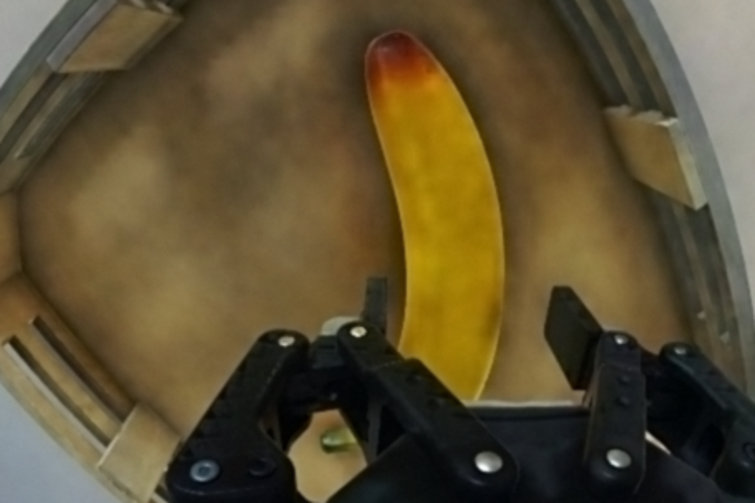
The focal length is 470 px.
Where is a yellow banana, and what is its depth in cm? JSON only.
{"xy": [450, 346], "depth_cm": 15.9}
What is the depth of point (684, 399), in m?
0.120
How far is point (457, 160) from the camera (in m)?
0.135
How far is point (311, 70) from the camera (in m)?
0.157
